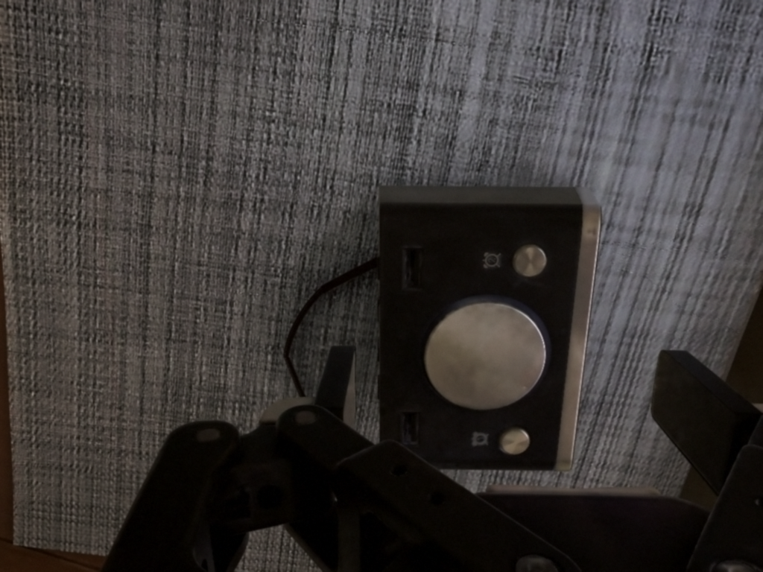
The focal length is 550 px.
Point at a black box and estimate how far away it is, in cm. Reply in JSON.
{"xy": [486, 369], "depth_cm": 18.1}
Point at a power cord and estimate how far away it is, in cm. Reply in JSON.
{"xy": [359, 270], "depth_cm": 23.6}
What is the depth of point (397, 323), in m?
0.180
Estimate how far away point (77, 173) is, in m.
0.232
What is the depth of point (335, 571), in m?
0.103
